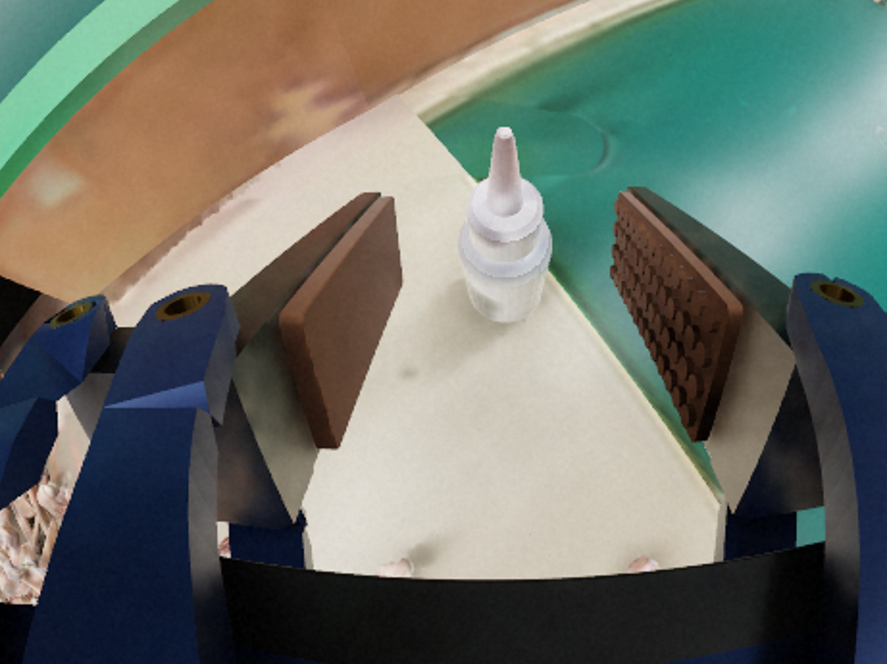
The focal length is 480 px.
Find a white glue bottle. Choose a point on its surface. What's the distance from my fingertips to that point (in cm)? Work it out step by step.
Where the fingertips would meet: at (505, 234), depth ≈ 10.0 cm
White glue bottle: at (510, 287), depth ≈ 11.9 cm
Ahead = object depth - fingertip depth = 11.9 - 10.0 = 1.9 cm
Right of the fingertips ≈ 0.2 cm
Down from the fingertips ≈ 0.9 cm
Total distance = √(ahead² + right² + down²) = √(1.9² + 0.2² + 0.9²) = 2.1 cm
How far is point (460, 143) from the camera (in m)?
0.173
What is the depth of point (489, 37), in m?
0.178
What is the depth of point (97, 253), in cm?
15.0
